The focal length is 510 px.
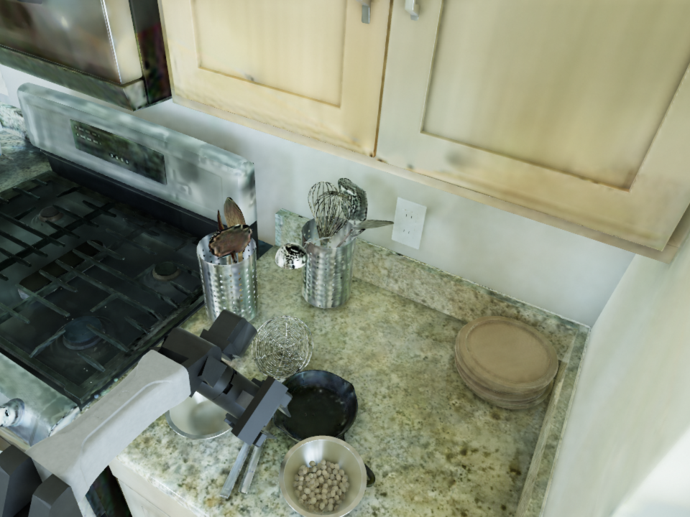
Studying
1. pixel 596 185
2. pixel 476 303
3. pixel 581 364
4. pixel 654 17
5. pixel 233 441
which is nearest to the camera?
pixel 654 17

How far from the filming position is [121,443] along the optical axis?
0.58 m

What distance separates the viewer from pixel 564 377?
37.04 inches

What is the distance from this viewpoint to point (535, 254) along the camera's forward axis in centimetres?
102.3

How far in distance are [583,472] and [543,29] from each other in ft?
1.56

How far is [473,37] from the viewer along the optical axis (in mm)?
558

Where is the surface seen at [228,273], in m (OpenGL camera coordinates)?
(-0.234, -0.031, -1.015)

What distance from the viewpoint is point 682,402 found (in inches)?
14.01

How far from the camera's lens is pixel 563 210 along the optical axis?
0.60 metres

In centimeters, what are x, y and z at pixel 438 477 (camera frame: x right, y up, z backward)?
(16.0, -37.5, -87.9)

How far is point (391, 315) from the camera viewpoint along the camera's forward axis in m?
1.18

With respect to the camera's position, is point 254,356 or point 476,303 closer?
point 254,356

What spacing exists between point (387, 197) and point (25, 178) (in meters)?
1.14

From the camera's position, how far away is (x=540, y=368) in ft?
3.24

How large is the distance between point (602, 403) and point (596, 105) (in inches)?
13.72

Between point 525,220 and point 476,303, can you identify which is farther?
point 476,303

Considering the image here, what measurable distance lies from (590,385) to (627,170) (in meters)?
0.36
